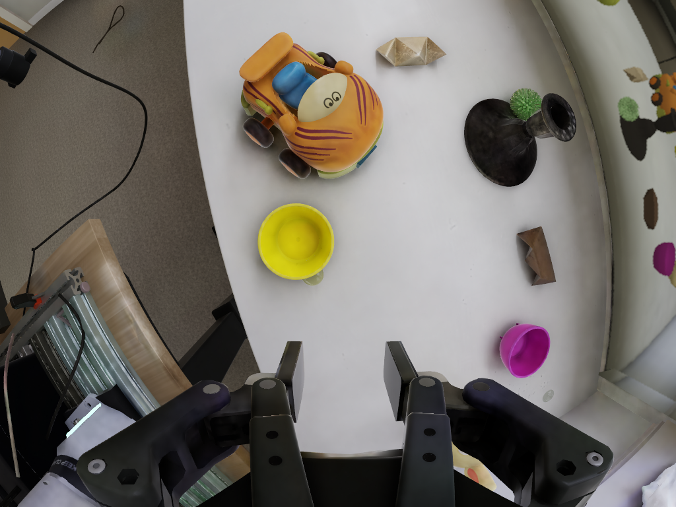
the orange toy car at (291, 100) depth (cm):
20.0
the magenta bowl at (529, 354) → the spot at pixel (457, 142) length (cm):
24.5
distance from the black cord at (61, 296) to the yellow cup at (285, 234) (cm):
32.1
